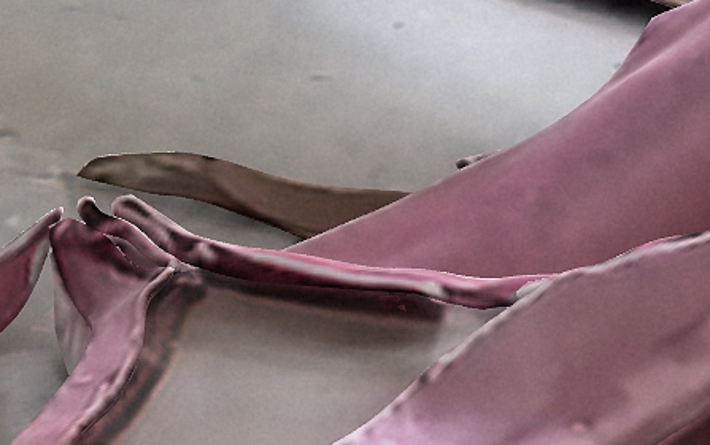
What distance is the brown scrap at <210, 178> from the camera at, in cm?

Relative to the camera, the brown scrap at <210, 178> sits at a depth of 63.6 cm.

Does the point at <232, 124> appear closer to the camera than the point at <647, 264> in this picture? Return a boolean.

False

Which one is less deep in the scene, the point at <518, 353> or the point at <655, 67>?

Of the point at <518, 353> and the point at <655, 67>, nearest the camera position is the point at <518, 353>.

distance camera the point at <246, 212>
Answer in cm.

The camera sees the point at <246, 212> at a depth of 63.3 cm.

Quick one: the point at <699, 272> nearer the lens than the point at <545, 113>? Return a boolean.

True

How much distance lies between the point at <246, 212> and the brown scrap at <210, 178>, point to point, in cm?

Straight-line distance, the point at <246, 212> to the brown scrap at <210, 178>: 1.0 cm.

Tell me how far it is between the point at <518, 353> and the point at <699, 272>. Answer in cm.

Going straight from the point at <518, 353> to the point at <699, 272> covers 3.8 cm.

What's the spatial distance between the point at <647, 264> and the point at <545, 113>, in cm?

The segment joining the point at <647, 264> and the point at <545, 113> has a length of 15.2 cm.

